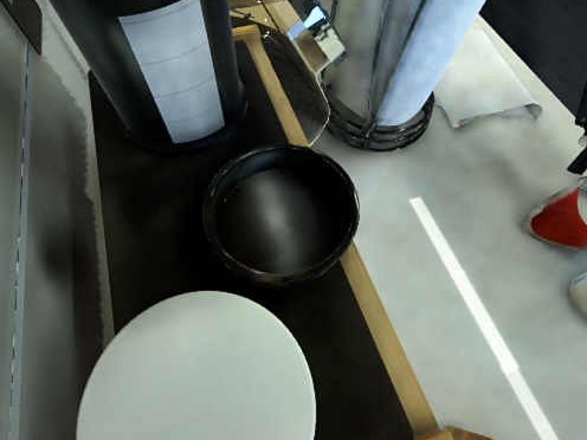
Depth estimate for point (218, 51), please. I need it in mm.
Around 134 mm
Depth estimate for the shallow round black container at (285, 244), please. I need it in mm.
Around 138 mm
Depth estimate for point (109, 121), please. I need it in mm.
Around 168 mm
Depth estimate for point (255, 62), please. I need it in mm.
Around 202 mm
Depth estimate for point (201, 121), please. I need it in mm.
Around 149 mm
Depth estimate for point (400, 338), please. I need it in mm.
Around 310 mm
